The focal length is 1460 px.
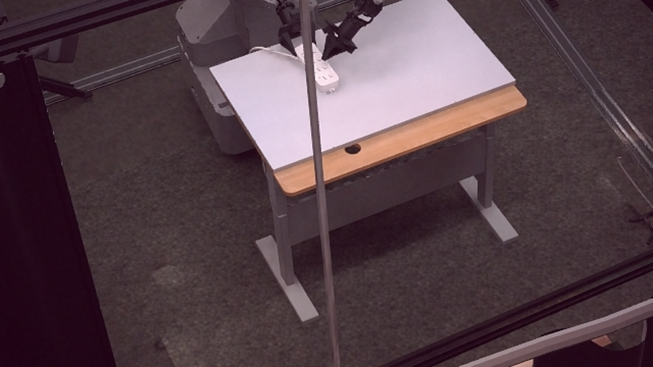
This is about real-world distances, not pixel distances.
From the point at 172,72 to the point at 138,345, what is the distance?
128.5 centimetres

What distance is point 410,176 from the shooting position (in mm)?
4633

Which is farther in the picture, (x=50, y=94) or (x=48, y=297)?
(x=50, y=94)

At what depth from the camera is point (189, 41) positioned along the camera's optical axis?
16.710 feet

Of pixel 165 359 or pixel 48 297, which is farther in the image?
pixel 165 359

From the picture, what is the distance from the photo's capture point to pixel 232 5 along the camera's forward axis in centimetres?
495.1

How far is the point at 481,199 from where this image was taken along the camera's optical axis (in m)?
4.899

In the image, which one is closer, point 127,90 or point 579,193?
point 579,193

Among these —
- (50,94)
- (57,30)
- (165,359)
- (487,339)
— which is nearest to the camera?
(57,30)

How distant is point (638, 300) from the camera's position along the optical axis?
4633 mm

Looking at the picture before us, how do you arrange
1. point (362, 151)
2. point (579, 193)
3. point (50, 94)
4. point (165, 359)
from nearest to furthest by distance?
point (362, 151) < point (165, 359) < point (579, 193) < point (50, 94)

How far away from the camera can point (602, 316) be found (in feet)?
15.080

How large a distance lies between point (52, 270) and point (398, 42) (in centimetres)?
208.4

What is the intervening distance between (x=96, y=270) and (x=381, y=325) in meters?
0.978

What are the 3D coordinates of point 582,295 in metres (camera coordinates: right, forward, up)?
(0.657, 3.758, -0.287)

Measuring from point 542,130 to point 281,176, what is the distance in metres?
1.319

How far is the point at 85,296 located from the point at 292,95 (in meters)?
1.777

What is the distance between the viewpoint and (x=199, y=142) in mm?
5246

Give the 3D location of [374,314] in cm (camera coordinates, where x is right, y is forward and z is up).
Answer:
(15.4, 465.6, -41.8)

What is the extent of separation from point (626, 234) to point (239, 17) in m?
1.478

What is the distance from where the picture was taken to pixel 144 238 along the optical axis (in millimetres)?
4941

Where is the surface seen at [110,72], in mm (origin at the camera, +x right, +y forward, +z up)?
(-813, 5504, 417)

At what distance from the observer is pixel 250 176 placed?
16.769 ft
